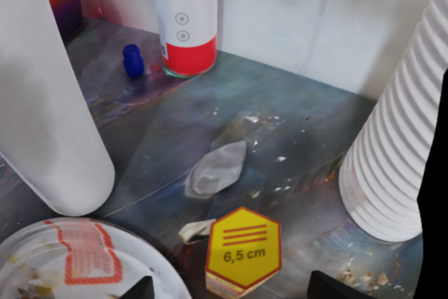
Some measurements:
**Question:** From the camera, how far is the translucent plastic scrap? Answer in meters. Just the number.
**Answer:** 0.232

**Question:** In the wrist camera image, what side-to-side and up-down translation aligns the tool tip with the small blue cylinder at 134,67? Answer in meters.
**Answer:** 0.084 left, 0.080 up

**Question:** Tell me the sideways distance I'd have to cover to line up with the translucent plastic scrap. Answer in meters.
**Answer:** 0.005 left

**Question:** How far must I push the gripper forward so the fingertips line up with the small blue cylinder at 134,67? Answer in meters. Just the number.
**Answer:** 0.215

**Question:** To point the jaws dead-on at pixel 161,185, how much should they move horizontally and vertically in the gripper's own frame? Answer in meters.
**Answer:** 0.045 left, 0.011 down

